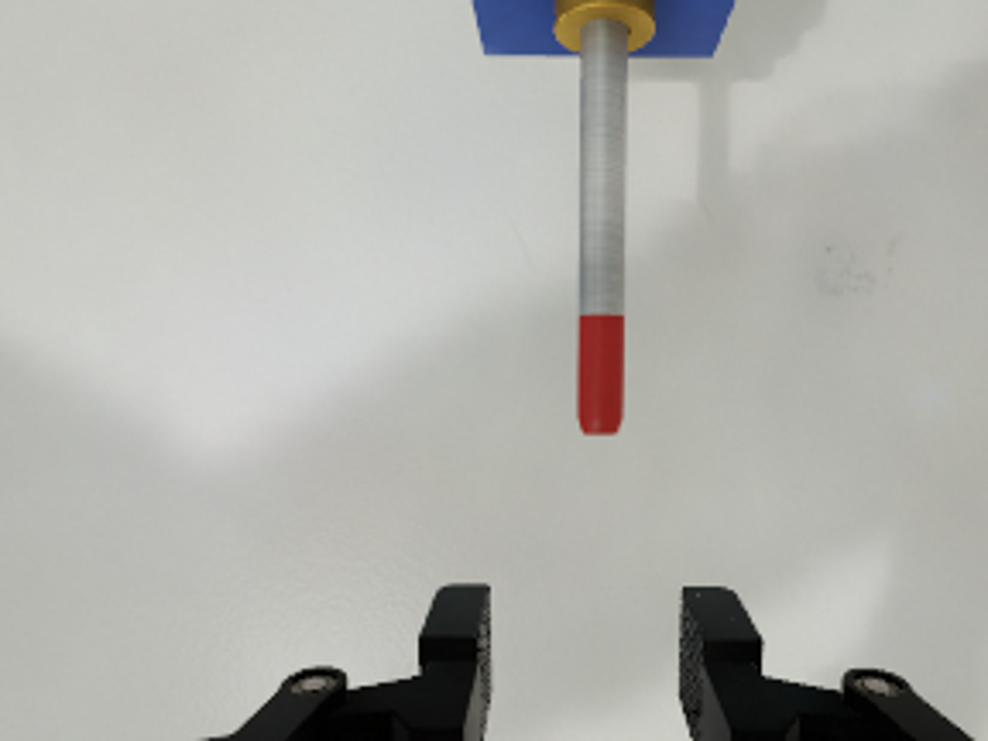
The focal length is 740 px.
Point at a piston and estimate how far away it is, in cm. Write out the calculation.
Pixel: (595, 348)
Edges: (599, 435), (605, 17)
Size in pixels = √((605 − 599)² + (435 − 17)²) = 418 px
Actual size ≈ 6.9 cm
Distance = focal length × actual size ÷ size in pixels = 740 × 6.9 ÷ 418 = 12.2 cm
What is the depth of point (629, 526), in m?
0.224
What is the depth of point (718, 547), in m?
0.224
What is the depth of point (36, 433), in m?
0.225
